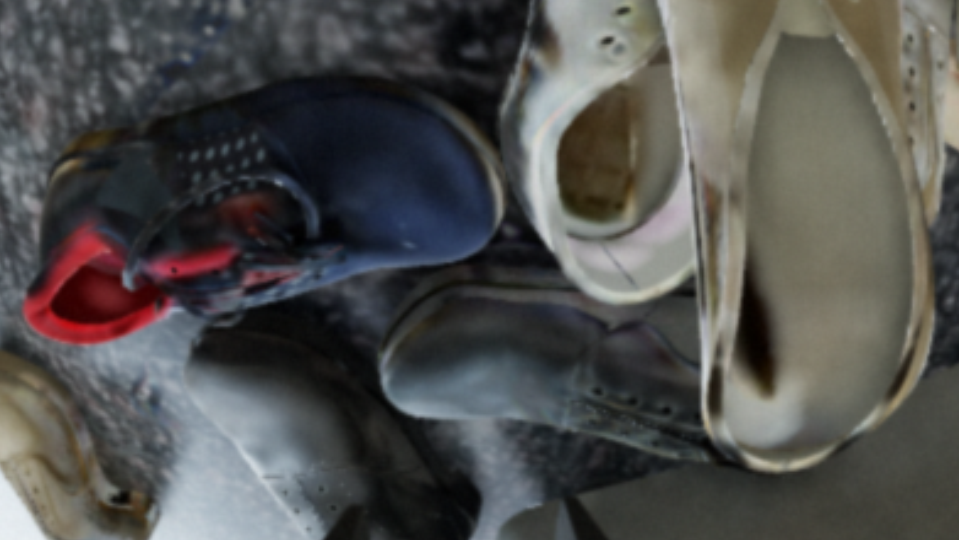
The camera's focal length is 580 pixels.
**Question:** How distant is the blue sneaker at pixel <361, 150> from the gripper fingertips? Report lengths in metres.
**Answer:** 0.150 metres

**Question:** what is distance of the beige shoe at pixel <810, 57> to the camera
Report lengths in metres.
**Answer:** 0.148 metres

**Question:** Measure the sideways offset of the beige shoe at pixel <810, 57> from the jaws. Report lengths in metres.
**Answer:** Right: 0.109 metres

**Question:** After a 0.2 metres push forward along its pointing axis, is the end effector still shy of the spot at <391, 126>?
**Answer:** No

